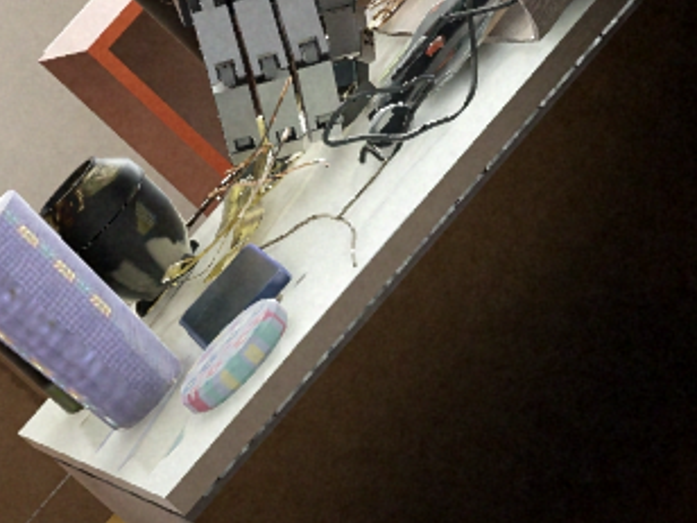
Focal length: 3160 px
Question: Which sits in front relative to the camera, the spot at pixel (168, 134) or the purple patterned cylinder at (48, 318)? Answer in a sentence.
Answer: The purple patterned cylinder at (48, 318) sits closer.

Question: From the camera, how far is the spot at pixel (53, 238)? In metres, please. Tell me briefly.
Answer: Approximately 2.24 metres.

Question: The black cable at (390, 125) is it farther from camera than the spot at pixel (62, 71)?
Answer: no

